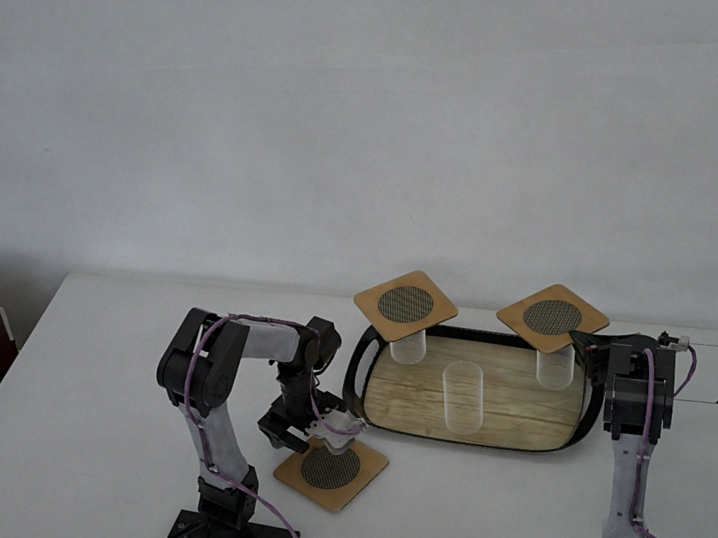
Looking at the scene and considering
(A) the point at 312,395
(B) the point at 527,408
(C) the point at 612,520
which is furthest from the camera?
(B) the point at 527,408

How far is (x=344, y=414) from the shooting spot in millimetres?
2035

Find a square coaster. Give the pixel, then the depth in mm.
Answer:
(540, 318), 2139 mm

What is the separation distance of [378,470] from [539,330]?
1.202 ft

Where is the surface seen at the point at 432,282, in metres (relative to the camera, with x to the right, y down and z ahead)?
(0.136, 0.026, 2.272)

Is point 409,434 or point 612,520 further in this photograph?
point 409,434

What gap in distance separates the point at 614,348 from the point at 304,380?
21.05 inches

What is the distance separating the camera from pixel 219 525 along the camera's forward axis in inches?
75.99

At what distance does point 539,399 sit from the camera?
219.2 centimetres

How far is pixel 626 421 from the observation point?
1648mm

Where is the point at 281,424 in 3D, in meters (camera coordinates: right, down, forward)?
(-0.131, 0.263, 2.069)

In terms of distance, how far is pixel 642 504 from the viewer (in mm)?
1699

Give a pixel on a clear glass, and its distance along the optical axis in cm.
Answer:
[468, 389], 206.2 cm

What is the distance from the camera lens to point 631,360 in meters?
1.712

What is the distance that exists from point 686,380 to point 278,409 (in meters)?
0.689

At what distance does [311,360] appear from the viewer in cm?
196.4

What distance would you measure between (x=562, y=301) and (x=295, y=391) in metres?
0.516

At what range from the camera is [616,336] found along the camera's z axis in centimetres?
204.9

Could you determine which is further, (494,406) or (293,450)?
(494,406)
